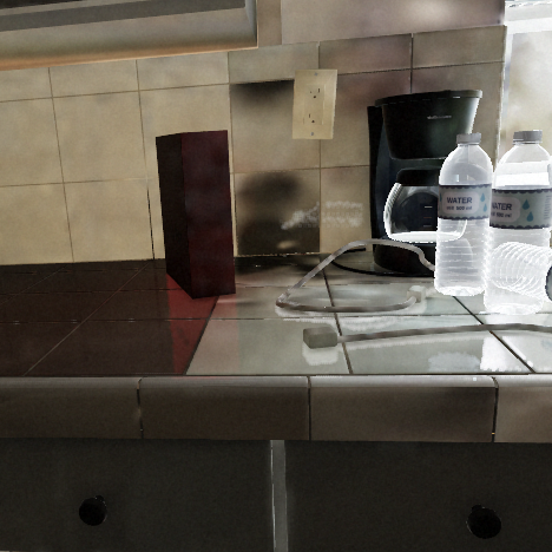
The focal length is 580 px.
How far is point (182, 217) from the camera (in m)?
0.794
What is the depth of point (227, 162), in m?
0.763
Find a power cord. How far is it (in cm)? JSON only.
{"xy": [326, 340], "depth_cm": 58.0}
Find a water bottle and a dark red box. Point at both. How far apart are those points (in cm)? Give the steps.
Water bottle: at (508, 268), depth ≈ 63.3 cm
Dark red box: at (181, 155), depth ≈ 75.0 cm
Gap across the image ≈ 39.8 cm
Depth gap = 75.0 - 63.3 = 11.7 cm
Distance = √(gap across the image² + depth gap²) = √(39.8² + 11.7²) = 41.5 cm
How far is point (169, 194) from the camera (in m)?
0.862
